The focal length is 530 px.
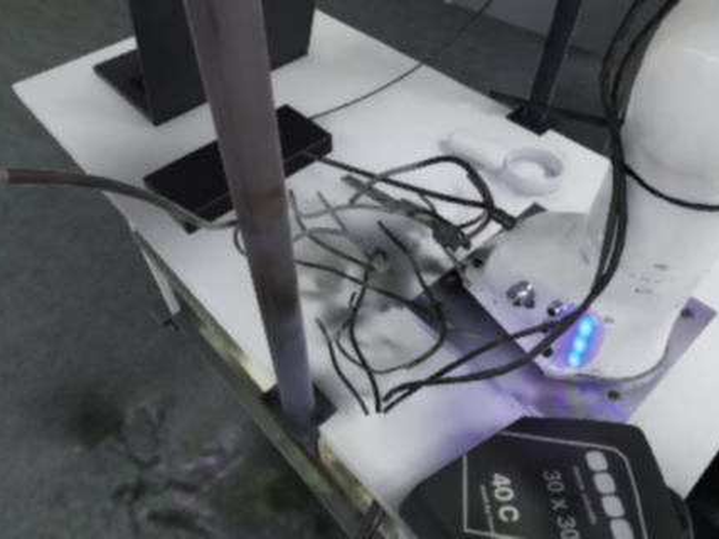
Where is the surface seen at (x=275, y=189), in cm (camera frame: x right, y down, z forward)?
(-5.0, -4.8, 31.3)

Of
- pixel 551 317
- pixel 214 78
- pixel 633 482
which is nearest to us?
pixel 214 78

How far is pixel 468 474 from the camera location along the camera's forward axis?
18.27 inches

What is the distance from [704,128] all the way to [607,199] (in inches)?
6.77

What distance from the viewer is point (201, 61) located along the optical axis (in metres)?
0.25

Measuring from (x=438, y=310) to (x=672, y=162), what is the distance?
12.36 inches

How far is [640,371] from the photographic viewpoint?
1.841 feet

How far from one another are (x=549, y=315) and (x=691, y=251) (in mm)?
145

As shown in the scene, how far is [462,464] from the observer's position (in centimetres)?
47.0

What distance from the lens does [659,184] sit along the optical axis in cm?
38.6

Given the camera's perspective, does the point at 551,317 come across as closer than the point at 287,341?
No

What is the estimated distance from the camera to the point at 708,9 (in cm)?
28.3

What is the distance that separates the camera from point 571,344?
0.55 meters

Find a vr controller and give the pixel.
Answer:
(477,152)

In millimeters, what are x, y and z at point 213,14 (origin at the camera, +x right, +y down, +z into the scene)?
(-63, -110, 226)

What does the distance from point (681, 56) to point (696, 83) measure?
1.7cm

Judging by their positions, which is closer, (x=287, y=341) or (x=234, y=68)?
(x=234, y=68)

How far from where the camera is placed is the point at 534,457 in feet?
1.55
